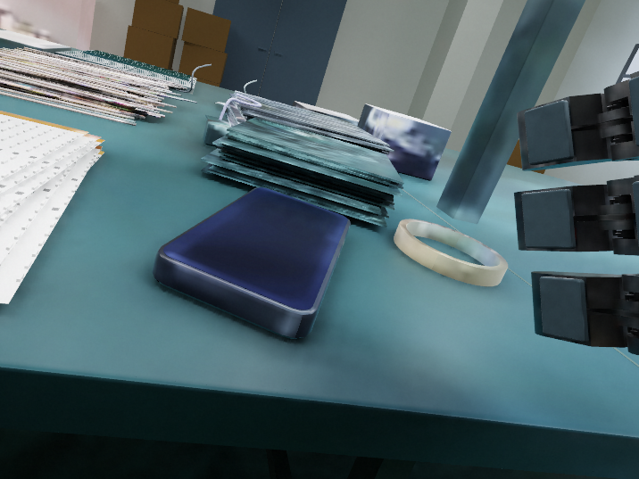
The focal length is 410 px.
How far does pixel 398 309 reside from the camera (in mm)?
248

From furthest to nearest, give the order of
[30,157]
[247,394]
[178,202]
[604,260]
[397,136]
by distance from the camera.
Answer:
[397,136], [604,260], [178,202], [30,157], [247,394]

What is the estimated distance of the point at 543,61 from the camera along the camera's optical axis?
43.9cm

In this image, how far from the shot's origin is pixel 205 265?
0.621ft

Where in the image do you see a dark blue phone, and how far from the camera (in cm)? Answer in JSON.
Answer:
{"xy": [217, 261], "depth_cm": 19.6}

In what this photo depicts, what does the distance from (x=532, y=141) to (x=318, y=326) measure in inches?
4.80

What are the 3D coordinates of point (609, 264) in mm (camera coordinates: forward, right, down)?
(526, 334, 26)

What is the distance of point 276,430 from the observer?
0.16 m

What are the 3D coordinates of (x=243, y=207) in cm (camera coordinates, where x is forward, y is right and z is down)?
(27.3, -5.2, -2.2)

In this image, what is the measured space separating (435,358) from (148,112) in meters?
0.45

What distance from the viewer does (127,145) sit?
1.218 feet

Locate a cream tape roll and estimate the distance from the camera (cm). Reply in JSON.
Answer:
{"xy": [452, 239], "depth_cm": 39.2}

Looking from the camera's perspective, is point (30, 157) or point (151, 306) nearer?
point (151, 306)

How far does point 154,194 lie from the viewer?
0.936 ft

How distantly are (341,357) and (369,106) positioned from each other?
621 millimetres

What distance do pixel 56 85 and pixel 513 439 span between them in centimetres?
56.2

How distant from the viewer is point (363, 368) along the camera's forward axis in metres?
0.19

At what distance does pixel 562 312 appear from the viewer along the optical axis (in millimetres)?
166

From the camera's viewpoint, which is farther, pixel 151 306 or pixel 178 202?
pixel 178 202
